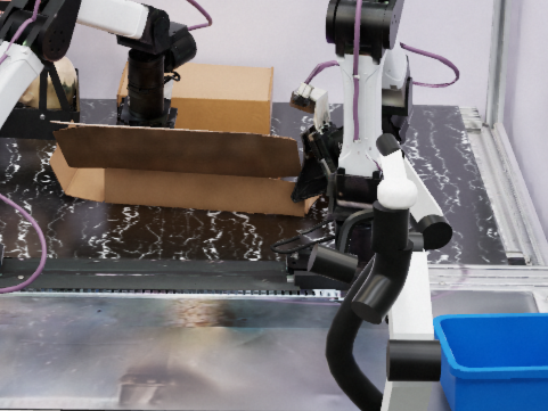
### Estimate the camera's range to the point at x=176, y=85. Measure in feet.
The photo places the point at x=176, y=85 at a depth of 12.4ft.

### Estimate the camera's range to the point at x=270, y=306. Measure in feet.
The photo places the point at x=270, y=306 at a depth of 10.1ft.

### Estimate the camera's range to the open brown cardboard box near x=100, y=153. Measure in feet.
The photo places the open brown cardboard box near x=100, y=153 at a depth of 11.0ft.

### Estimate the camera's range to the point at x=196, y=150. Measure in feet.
The photo places the point at x=196, y=150 at a depth of 10.9ft.

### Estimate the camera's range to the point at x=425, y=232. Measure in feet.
The photo places the point at x=425, y=232 at a depth of 8.3ft.

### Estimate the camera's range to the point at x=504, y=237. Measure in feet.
The photo places the point at x=504, y=237 at a depth of 11.3ft.

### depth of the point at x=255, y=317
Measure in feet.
The camera is separated from the point at x=255, y=317 by 10.0ft.

